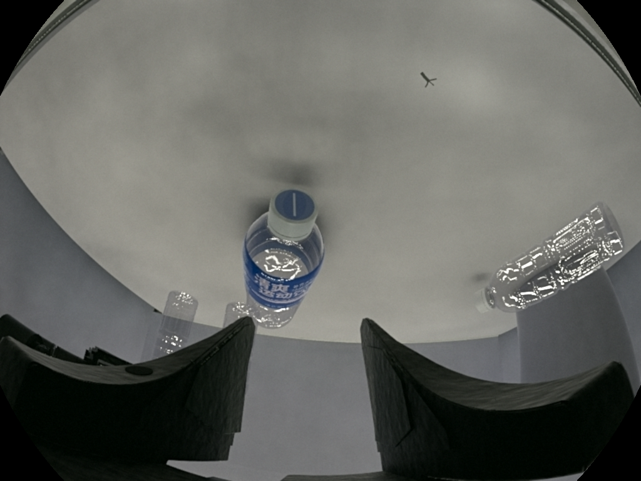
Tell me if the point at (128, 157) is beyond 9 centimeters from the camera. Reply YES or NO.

YES

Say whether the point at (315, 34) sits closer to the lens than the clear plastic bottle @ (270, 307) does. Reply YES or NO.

YES

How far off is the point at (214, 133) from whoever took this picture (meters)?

~0.14 meters

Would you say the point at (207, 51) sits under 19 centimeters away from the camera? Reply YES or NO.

YES

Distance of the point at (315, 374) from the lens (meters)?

~0.60 meters

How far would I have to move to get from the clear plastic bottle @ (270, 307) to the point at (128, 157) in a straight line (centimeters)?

~19 centimeters

